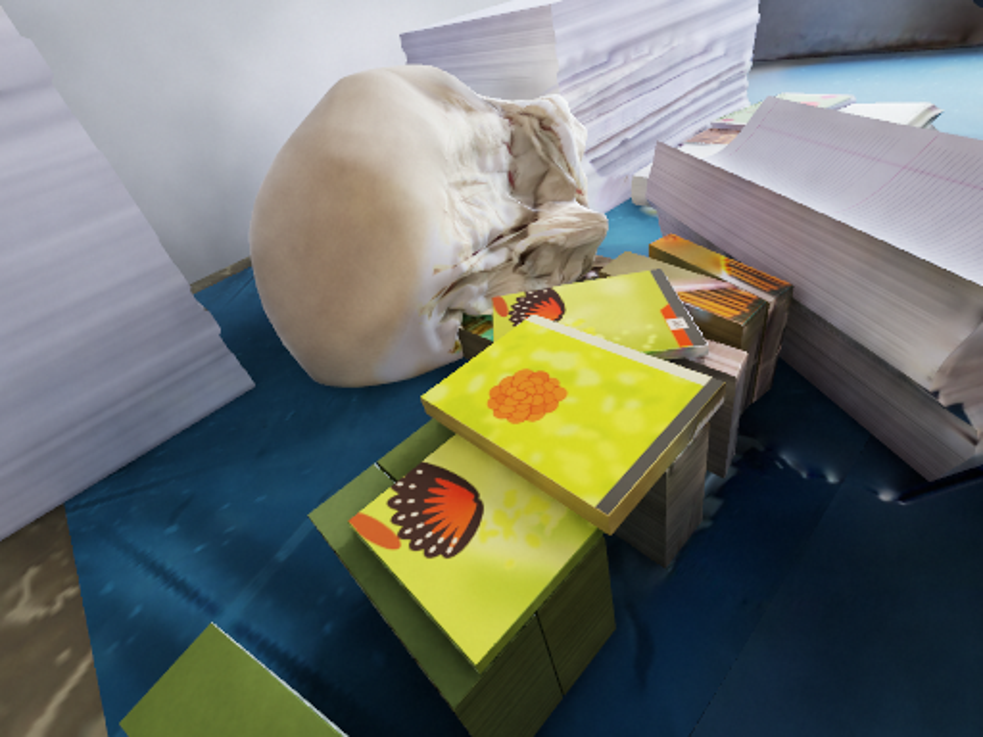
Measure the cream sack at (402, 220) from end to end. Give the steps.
True size ≈ 63.0 cm
Edge pixels: (251, 255), (587, 178)
Apparent size = √((587 − 251)² + (255 − 178)²) = 345 px
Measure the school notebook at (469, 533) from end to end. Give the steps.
True size ≈ 12.8 cm
Edge pixels: (413, 598), (520, 475)
Apparent size = √((520 − 413)² + (598 − 475)²) = 163 px
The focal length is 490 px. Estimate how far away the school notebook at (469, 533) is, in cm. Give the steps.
Depth = focal length × true size / apparent size = 490 × 12.8 / 163 = 38.5 cm
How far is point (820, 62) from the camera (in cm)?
193.4
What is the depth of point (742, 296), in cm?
58.3
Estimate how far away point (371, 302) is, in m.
0.767
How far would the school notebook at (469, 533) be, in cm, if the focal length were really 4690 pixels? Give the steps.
Depth = focal length × true size / apparent size = 4690 × 12.8 / 163 = 368.3 cm
